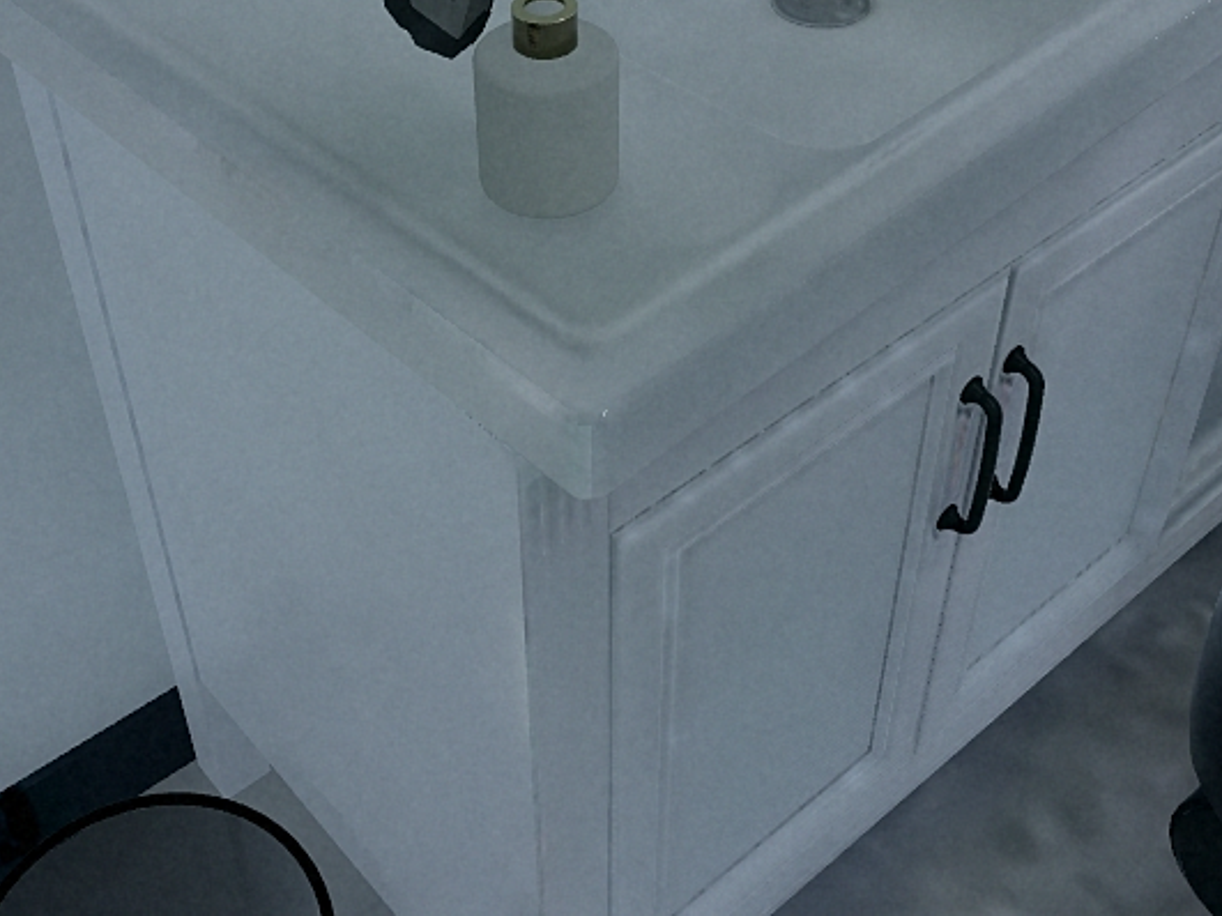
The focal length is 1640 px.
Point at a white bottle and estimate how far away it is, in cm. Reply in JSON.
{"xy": [551, 157], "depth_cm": 73.1}
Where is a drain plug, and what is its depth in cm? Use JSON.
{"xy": [836, 3], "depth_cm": 112.9}
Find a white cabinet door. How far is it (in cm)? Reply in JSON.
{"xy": [1170, 238], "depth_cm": 102.8}
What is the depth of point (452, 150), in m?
0.806
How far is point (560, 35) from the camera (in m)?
0.714
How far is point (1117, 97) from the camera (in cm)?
80.4
